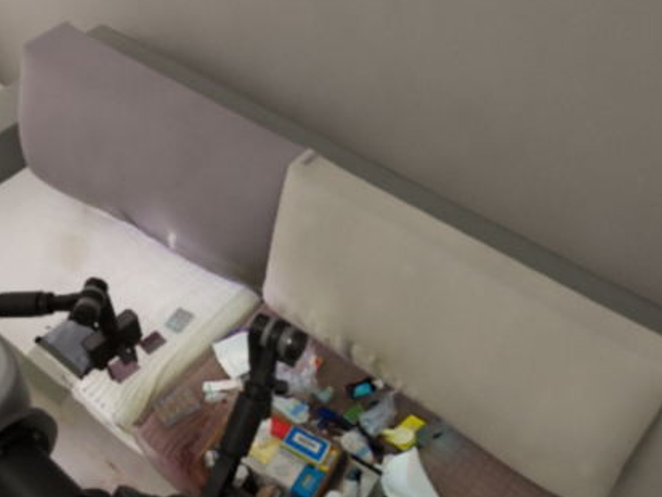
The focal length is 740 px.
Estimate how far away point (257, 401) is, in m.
1.379
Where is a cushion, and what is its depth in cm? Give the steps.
Position in the image: (550, 391)
Edge pixels: (272, 238), (645, 432)
Apparent span = √((645 - 272)² + (432 - 238)²) = 420 px
Physical span ≈ 89.9 cm
Distance = focal length · physical span / apparent span = 740 · 89.9 / 420 = 158.4 cm
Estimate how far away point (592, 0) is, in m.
1.413
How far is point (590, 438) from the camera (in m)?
1.502
